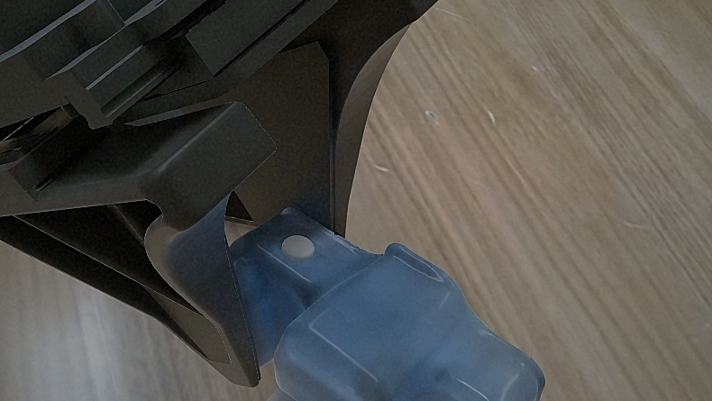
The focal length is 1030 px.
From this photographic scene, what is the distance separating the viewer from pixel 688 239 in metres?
0.38

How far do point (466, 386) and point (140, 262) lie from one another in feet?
0.25

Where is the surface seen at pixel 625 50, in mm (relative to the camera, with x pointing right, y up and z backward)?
(115, 64, -442)

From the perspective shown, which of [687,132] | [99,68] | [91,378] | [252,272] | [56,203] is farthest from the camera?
[687,132]

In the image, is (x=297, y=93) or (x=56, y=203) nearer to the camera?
(x=56, y=203)

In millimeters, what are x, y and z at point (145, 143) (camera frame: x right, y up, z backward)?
(-35, 9, -172)

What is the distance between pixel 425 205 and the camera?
1.260ft

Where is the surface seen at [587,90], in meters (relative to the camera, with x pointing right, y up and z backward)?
(0.095, 0.045, -0.426)

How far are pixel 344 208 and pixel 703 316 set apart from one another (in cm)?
17.0

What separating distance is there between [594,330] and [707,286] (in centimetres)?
4.8

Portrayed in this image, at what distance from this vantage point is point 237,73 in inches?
6.23

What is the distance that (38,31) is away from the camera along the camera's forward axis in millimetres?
179

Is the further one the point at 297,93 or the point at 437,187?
the point at 437,187

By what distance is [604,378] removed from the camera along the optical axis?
0.34 metres

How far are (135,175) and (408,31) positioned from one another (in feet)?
0.99

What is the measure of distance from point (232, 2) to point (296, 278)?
0.09 metres

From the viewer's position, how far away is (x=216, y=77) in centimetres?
15.8

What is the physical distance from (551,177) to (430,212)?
0.166 feet

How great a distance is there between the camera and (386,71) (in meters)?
0.43

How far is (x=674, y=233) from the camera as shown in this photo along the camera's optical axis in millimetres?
380

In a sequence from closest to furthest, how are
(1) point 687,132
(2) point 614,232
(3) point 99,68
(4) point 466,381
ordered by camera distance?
(3) point 99,68 < (4) point 466,381 < (2) point 614,232 < (1) point 687,132

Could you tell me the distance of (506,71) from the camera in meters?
0.43

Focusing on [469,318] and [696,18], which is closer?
[469,318]
